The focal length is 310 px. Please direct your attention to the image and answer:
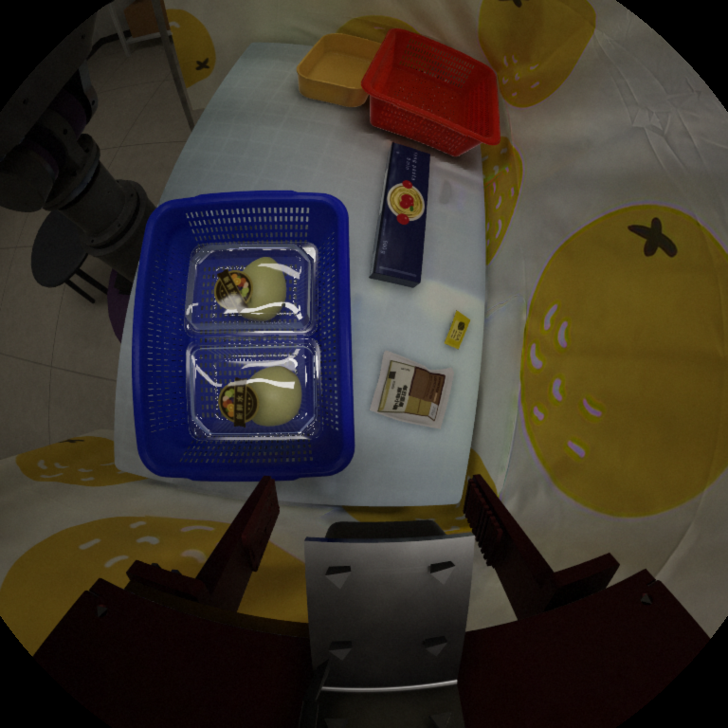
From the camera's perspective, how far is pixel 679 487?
5.75 inches

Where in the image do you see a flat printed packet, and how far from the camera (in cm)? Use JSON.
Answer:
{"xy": [405, 396], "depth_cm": 45.1}

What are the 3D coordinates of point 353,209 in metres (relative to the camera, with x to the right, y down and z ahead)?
(-0.018, -0.256, 0.464)

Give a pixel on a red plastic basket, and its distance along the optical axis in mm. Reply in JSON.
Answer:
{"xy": [482, 101], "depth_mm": 459}

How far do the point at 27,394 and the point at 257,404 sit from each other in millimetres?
1631

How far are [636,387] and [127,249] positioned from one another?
76.0 centimetres

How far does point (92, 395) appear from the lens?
37.51 inches

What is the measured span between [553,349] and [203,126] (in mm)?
710

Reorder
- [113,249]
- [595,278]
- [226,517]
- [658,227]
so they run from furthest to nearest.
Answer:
[113,249] → [226,517] → [595,278] → [658,227]

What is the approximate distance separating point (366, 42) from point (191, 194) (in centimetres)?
55.1

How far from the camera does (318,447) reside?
1.229 feet

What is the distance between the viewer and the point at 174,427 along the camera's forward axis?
0.353 m

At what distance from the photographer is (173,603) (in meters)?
0.052

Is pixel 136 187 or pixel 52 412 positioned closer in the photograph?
pixel 136 187

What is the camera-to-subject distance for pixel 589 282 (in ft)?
0.916

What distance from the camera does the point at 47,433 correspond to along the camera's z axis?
0.872 meters

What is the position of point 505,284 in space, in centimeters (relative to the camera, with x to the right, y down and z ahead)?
(23.6, -13.2, 45.9)

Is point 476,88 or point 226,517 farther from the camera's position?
point 476,88

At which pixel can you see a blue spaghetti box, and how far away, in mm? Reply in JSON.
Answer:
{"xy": [404, 268], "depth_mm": 444}

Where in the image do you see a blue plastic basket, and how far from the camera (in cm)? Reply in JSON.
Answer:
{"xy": [164, 247], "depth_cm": 32.4}

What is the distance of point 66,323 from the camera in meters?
0.922

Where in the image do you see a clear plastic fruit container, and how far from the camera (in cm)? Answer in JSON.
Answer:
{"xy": [290, 382], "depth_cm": 35.7}
